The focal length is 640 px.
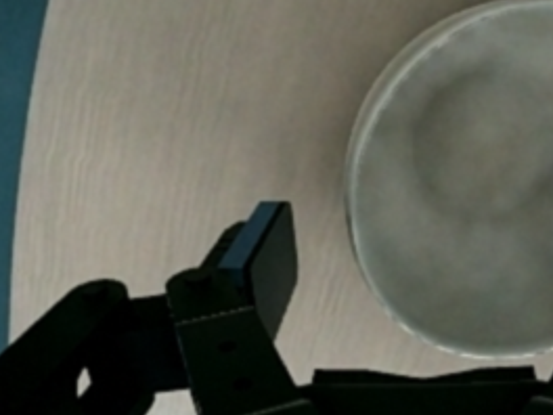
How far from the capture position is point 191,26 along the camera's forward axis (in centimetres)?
18.6

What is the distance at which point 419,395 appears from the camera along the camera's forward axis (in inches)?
3.16

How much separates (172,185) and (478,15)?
0.111 metres

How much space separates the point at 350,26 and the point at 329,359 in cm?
11.9

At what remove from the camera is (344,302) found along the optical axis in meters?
0.222

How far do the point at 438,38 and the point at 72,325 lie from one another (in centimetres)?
9.6

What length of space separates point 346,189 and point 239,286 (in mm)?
41

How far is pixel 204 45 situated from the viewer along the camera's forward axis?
188 mm

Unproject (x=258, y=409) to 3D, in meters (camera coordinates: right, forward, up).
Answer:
(-0.003, 0.073, -0.023)

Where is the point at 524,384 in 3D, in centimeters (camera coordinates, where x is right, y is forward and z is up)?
(3.2, 7.8, -2.4)

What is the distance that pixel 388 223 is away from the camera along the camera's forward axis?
18.9 cm

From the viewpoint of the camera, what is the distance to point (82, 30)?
7.30 inches

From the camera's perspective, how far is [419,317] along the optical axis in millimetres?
172

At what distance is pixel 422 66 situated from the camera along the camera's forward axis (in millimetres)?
173

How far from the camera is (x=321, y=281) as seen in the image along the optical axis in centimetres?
21.9

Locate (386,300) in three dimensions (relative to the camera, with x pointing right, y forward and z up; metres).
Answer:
(0.027, 0.161, -0.024)

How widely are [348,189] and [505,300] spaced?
0.075 metres
